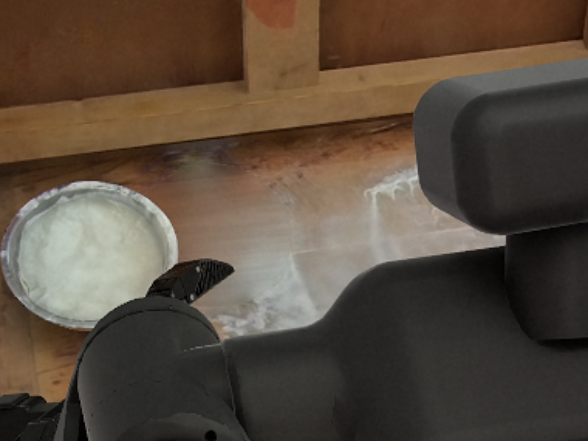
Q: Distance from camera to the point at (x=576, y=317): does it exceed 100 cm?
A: Yes.
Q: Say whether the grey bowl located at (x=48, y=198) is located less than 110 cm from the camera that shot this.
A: No.
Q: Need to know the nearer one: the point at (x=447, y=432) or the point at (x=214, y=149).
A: point at (x=447, y=432)
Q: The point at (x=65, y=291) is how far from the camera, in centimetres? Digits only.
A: 220
